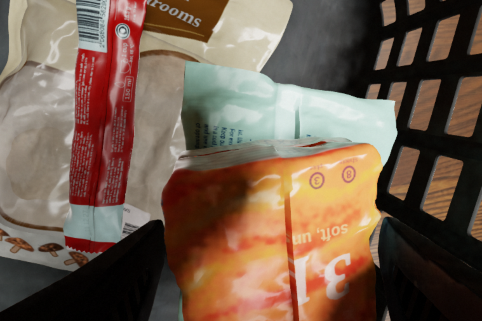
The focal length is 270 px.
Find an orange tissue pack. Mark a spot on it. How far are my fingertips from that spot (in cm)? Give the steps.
Where the fingertips would meet: at (270, 235), depth ≈ 9.5 cm
Orange tissue pack: at (264, 217), depth ≈ 6.4 cm
Ahead = object depth - fingertip depth = 6.4 - 9.5 = -3.1 cm
Right of the fingertips ≈ -0.1 cm
Down from the fingertips ≈ -1.7 cm
Total distance = sqrt(ahead^2 + right^2 + down^2) = sqrt((-3.1)^2 + (-0.1)^2 + (-1.7)^2) = 3.5 cm
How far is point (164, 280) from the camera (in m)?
0.194
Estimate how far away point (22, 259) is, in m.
0.159
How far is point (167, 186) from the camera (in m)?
0.059
